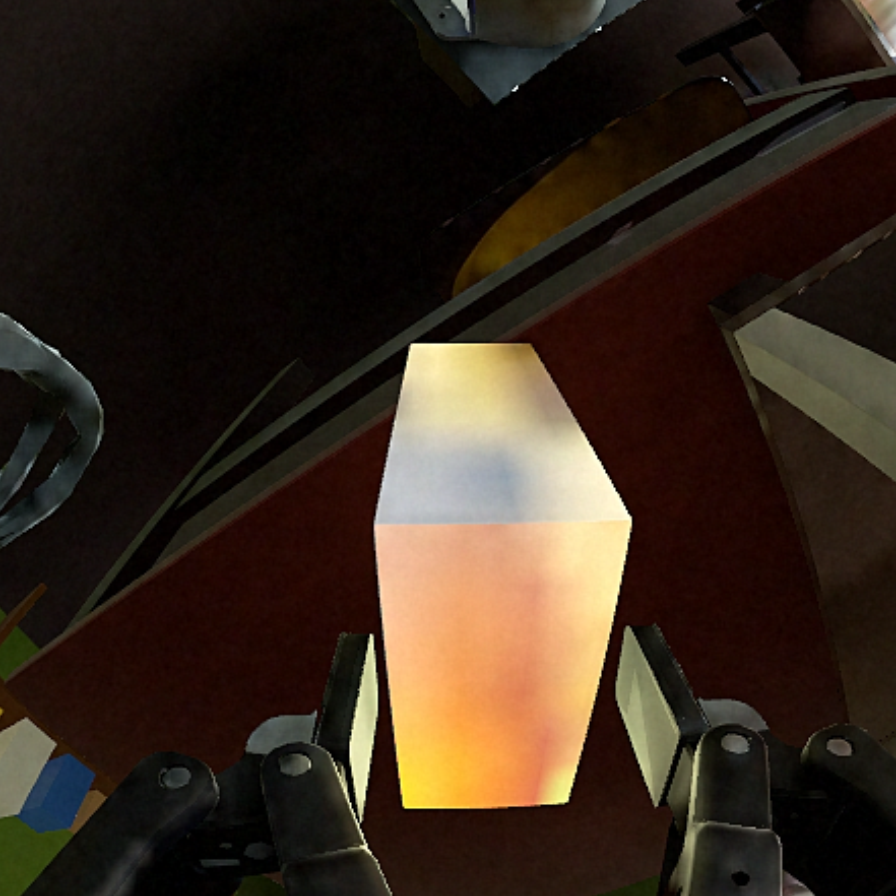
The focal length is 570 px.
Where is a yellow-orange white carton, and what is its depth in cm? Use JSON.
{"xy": [478, 626], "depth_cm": 10.0}
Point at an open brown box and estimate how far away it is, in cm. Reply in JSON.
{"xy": [827, 19], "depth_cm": 38.4}
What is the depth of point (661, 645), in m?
0.109
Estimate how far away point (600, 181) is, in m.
0.510
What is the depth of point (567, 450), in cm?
11.7
